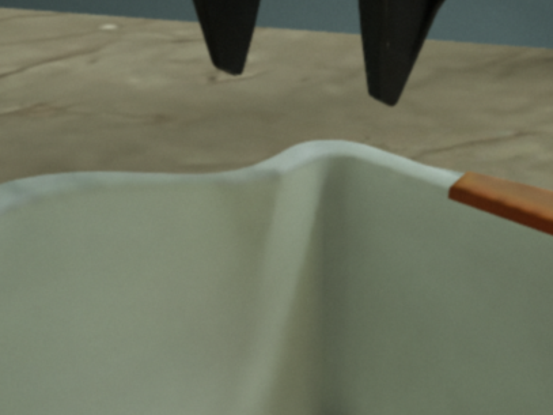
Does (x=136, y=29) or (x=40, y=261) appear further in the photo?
(x=136, y=29)

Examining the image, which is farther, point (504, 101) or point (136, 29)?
point (136, 29)

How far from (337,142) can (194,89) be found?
0.239 m

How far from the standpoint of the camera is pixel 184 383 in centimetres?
30.6

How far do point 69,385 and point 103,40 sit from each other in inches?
15.11

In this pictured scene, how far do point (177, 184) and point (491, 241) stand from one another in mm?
95

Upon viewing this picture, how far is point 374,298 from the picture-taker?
14.03 inches

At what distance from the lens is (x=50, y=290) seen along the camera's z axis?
0.253 meters

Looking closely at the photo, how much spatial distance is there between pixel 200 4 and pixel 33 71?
279 mm

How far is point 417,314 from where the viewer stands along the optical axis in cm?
35.0

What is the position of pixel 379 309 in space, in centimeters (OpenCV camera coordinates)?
(3.1, 3.0, 35.7)

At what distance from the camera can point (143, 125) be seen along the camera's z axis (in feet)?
1.792

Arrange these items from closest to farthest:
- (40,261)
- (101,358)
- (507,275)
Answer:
(40,261), (101,358), (507,275)

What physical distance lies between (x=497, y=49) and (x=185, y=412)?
1.249 feet

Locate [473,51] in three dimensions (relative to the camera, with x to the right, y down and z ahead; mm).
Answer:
(105, -83, 633)

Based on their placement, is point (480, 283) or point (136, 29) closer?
point (480, 283)

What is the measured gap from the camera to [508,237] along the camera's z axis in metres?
0.326

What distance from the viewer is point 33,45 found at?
2.020ft

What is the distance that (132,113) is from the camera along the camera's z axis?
556 millimetres

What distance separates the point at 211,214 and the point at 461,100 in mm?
306

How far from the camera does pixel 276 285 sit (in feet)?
1.108

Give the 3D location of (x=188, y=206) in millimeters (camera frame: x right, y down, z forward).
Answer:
(-22, 0, 291)

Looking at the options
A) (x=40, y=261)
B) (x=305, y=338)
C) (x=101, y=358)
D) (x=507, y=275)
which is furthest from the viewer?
(x=305, y=338)
